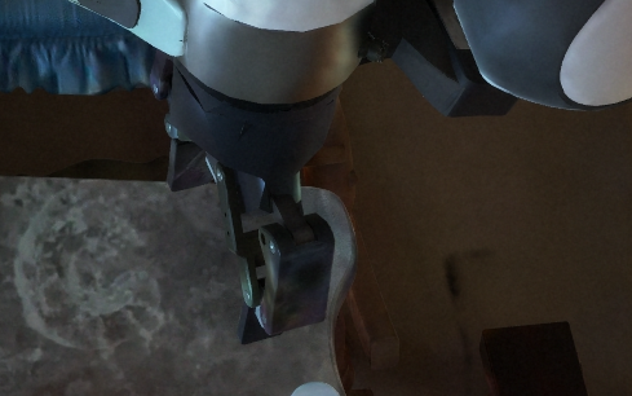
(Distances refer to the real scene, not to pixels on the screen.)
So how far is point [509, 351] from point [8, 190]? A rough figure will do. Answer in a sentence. From point [509, 351] to point [8, 190] it is 0.6 m.
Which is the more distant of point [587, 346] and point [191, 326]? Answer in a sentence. Comparing point [587, 346] with point [191, 326], the object at greater depth is point [587, 346].
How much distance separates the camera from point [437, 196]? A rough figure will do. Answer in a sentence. The camera is separated from point [437, 196] by 2.3 m.
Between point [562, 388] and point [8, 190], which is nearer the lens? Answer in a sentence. Comparing how far point [8, 190] and point [562, 388] are from the camera, the nearer is point [8, 190].
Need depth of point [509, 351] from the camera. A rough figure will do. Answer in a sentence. From the viewpoint of this photo, point [509, 351] is 2.1 m away.
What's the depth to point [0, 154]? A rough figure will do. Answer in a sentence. The camera sees point [0, 154] at a depth of 2.3 m.
